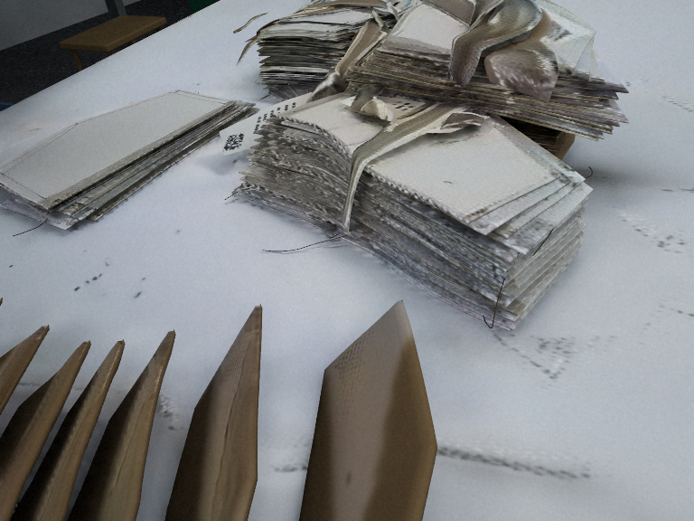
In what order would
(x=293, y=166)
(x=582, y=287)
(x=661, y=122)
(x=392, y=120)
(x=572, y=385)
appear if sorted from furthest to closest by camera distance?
(x=661, y=122)
(x=293, y=166)
(x=392, y=120)
(x=582, y=287)
(x=572, y=385)

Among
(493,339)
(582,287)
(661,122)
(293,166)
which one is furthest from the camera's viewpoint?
(661,122)

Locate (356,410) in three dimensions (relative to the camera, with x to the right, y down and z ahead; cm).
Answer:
(0.3, 5.3, 18.0)

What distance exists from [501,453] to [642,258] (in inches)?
5.54

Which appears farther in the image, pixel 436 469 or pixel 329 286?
pixel 329 286

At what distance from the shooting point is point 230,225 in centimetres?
30.7

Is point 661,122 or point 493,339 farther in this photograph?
point 661,122

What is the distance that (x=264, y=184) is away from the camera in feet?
1.04

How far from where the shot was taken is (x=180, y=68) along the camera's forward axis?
0.52m

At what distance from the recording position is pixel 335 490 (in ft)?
0.54

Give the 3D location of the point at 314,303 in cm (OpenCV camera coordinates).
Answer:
(-1.6, 2.1, 25.2)

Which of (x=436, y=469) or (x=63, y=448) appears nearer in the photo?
(x=63, y=448)

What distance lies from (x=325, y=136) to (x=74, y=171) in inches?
7.07

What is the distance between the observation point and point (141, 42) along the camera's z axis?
1.969ft

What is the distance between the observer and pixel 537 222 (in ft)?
0.71

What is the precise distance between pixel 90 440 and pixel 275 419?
2.91 inches

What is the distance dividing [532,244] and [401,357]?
7.6cm

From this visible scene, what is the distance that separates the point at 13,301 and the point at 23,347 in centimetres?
8.5

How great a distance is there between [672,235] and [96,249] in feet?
1.06

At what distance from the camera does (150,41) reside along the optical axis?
1.978 ft

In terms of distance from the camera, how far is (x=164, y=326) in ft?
0.81

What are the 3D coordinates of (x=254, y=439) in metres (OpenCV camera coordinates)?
(-0.027, 0.052, 0.148)

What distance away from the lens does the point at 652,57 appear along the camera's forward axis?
46.0cm
